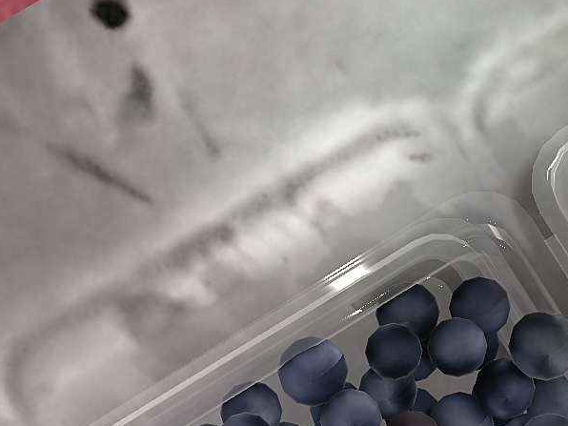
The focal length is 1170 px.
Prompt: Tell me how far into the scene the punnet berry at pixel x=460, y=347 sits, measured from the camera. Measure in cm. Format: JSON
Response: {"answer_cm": 24.6}

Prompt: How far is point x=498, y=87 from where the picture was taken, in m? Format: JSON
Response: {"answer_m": 0.265}

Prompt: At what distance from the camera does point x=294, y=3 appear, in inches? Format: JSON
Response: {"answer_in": 10.4}

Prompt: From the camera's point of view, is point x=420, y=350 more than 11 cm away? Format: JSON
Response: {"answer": true}

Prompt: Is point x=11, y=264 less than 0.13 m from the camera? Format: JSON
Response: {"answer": false}

